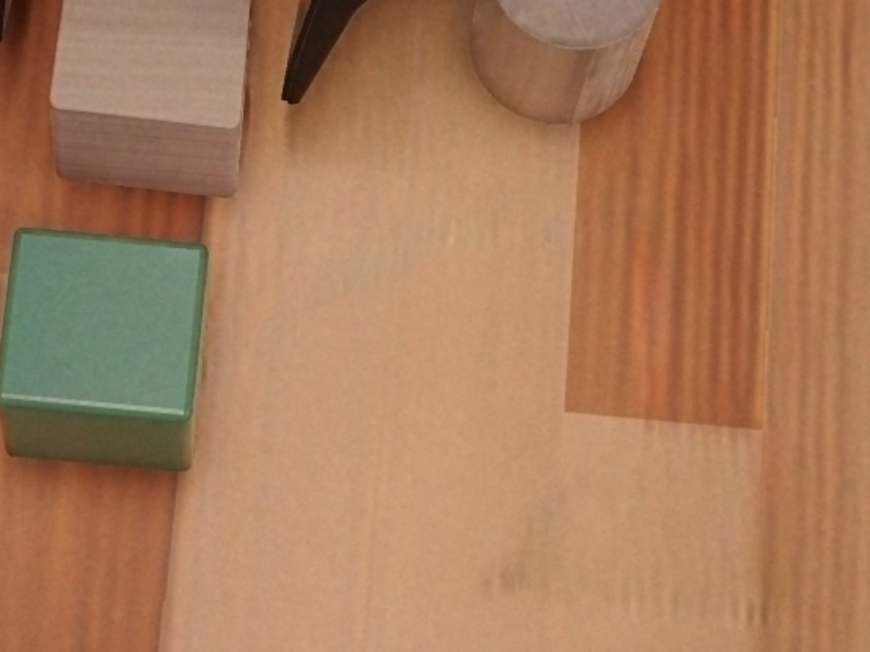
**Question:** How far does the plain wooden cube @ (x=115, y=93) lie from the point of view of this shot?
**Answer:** 45.8 cm

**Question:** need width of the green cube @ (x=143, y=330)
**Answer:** 3.0 cm

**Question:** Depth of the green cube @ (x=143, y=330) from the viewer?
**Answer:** 44.7 cm

